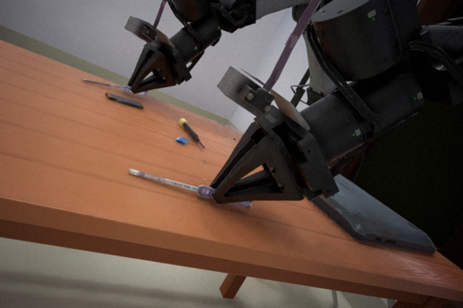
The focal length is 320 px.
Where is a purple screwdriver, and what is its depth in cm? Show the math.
Location: (201, 189)
Edges: (129, 169), (211, 193)
Span in pixels = √((211 − 129)² + (193 − 169)²) = 85 px
Physical span ≈ 8.3 cm
Distance = focal length × physical span ÷ span in pixels = 320 × 8.3 ÷ 85 = 31.2 cm
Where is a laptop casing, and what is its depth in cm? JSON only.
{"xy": [394, 226], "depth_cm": 45.5}
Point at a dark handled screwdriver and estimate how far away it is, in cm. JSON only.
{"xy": [186, 126], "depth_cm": 53.1}
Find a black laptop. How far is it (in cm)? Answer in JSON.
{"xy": [330, 214], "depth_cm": 44.0}
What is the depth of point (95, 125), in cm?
38.2
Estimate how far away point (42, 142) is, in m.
0.29
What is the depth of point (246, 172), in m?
0.30
